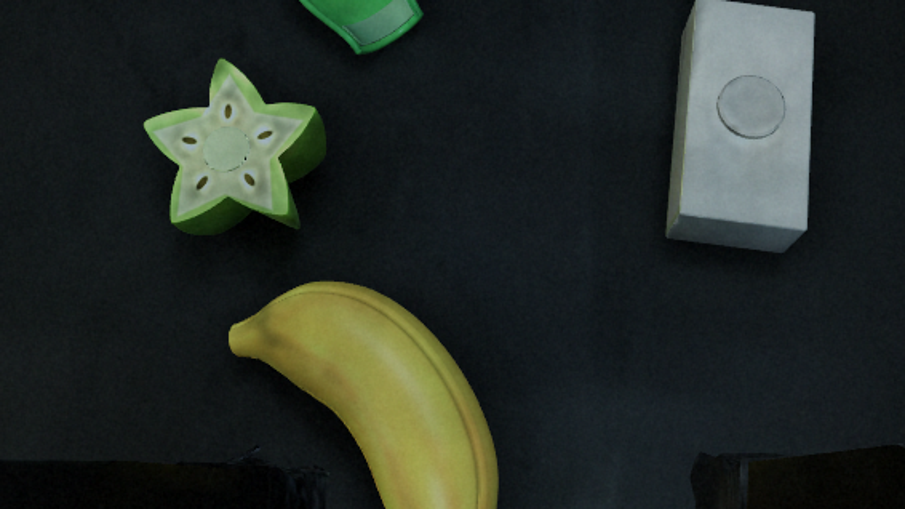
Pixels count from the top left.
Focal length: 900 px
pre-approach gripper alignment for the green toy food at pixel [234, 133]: left by 7.4 centimetres and up by 6.1 centimetres
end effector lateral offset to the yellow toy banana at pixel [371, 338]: left by 3.5 centimetres
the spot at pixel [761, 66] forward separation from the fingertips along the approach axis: 12.4 centimetres
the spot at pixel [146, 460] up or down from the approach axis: down
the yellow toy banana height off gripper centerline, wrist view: up by 1.0 centimetres
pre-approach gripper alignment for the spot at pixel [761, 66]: right by 7.4 centimetres and up by 8.1 centimetres
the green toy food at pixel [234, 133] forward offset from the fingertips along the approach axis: 9.8 centimetres
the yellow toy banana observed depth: 22.7 centimetres
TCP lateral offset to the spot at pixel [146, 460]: left by 10.0 centimetres
